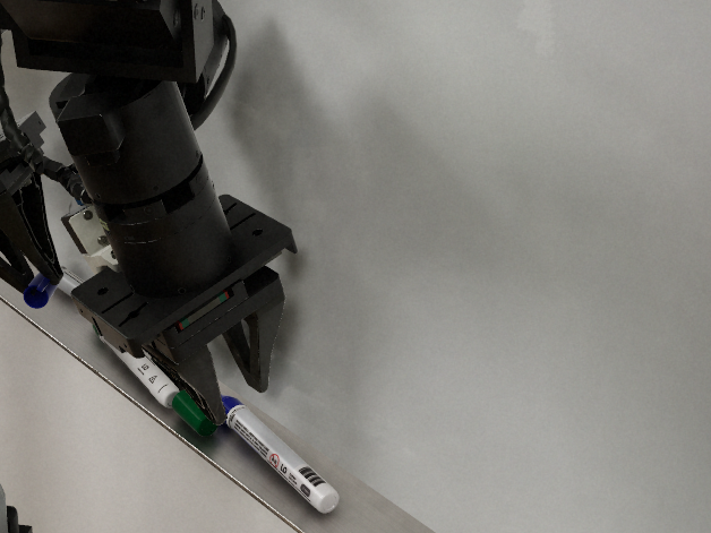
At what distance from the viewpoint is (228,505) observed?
0.854 m

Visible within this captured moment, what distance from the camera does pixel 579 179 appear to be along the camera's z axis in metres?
0.510

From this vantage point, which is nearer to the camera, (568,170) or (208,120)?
(568,170)

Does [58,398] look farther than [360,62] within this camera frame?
Yes

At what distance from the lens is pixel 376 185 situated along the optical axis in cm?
60.8

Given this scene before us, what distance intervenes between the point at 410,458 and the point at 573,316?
0.149 meters

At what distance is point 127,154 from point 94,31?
0.061 meters

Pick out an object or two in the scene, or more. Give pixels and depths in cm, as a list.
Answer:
- blue marker (277,454): 67.9 cm
- blue cap (45,291): 77.8 cm

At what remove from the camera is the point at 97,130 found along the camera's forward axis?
0.519 m

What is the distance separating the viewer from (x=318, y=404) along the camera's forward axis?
27.16 inches

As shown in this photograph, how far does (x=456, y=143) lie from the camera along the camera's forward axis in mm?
559

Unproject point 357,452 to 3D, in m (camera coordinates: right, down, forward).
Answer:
(0.001, 0.102, 0.673)

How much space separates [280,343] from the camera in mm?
704

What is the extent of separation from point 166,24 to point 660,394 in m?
0.251

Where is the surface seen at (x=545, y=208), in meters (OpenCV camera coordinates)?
(0.082, -0.025, 0.528)

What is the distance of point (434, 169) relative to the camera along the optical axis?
0.574 m

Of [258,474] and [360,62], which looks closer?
[360,62]

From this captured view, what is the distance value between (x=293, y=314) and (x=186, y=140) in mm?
160
